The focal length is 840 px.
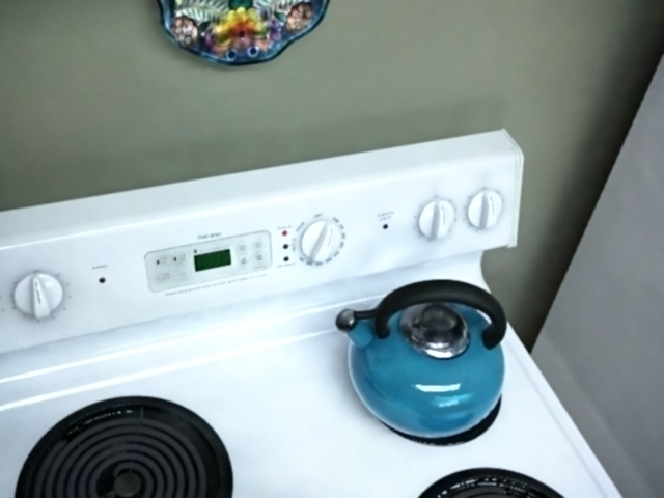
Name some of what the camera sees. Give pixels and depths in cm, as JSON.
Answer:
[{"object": "kettle lid", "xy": [417, 326], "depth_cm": 102.3}, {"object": "stove knob", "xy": [32, 297], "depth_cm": 91.6}, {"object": "blue kettle", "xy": [395, 384], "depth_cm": 100.6}]

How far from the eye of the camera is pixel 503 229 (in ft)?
3.773

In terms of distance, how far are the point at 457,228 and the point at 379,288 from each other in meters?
0.164

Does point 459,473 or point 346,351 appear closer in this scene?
point 459,473

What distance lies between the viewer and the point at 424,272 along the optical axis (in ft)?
4.066

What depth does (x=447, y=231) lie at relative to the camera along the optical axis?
111.6cm

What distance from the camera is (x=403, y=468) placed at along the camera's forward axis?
1041mm

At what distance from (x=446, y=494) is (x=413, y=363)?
0.169 metres

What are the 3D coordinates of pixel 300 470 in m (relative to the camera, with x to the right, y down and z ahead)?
(-0.038, 0.269, 1.024)

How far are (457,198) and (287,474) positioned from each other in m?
0.409

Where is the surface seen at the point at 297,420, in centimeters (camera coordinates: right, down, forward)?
(-4.4, 21.8, 107.3)

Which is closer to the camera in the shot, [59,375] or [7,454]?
[7,454]

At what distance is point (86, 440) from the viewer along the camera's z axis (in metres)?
1.033

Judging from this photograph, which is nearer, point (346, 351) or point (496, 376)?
point (496, 376)

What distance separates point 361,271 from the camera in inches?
42.95

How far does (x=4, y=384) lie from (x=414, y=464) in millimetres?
521

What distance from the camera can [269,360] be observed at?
1134 mm

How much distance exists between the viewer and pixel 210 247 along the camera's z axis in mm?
994
